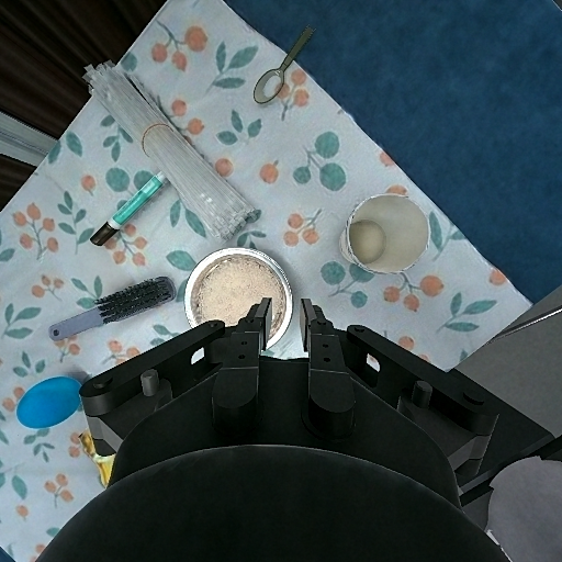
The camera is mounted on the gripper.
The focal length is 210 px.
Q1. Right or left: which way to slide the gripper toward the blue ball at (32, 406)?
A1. From what I can see, left.

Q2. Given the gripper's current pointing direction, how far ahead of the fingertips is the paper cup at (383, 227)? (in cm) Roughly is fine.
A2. 12 cm or so.

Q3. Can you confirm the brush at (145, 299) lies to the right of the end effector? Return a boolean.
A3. False

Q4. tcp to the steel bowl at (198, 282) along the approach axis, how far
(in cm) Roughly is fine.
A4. 11 cm from the fingertips.

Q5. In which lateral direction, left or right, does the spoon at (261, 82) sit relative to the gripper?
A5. That's left.

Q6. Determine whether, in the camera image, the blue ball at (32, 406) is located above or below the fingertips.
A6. In the camera image, the blue ball at (32, 406) is below the fingertips.

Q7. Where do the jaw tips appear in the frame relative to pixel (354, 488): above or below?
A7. The jaw tips appear above pixel (354, 488) in the frame.

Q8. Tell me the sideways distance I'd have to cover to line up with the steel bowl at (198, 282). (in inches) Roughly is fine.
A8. Maybe 4 in to the left.

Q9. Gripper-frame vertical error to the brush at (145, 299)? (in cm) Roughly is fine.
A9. Go 3 cm down.

